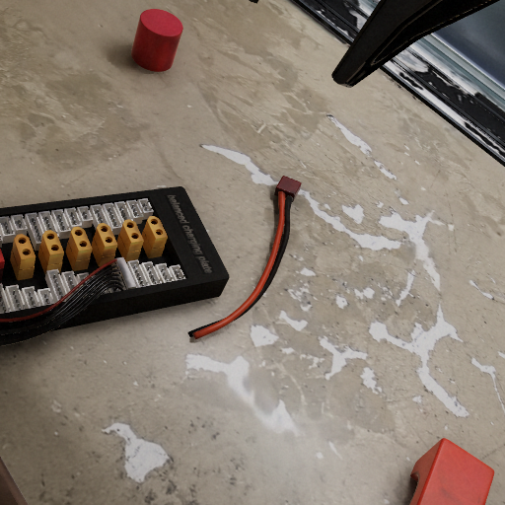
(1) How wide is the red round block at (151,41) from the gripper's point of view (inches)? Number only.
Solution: 1.2
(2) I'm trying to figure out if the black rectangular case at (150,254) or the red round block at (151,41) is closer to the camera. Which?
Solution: black rectangular case
